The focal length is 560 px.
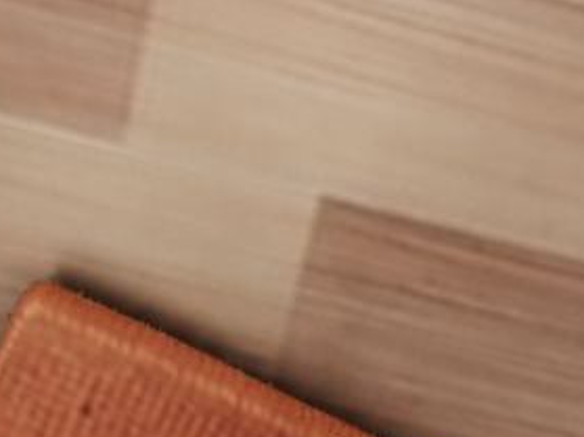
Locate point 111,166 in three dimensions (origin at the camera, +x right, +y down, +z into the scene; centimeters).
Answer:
(-2.8, -0.8, 8.3)

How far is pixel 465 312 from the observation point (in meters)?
0.091

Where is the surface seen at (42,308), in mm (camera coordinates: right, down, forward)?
(-36, 13, 75)

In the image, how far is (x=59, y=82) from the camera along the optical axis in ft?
0.268

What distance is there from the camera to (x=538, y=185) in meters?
0.090

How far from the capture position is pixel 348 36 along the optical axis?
0.279 feet

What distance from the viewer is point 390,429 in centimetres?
9.1

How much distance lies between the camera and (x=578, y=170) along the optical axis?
9.0 cm

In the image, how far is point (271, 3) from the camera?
3.29 inches

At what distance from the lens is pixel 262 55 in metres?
0.084

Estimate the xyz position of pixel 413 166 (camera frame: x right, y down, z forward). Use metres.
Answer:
(0.018, -0.008, 0.088)

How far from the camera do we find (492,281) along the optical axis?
0.090 m
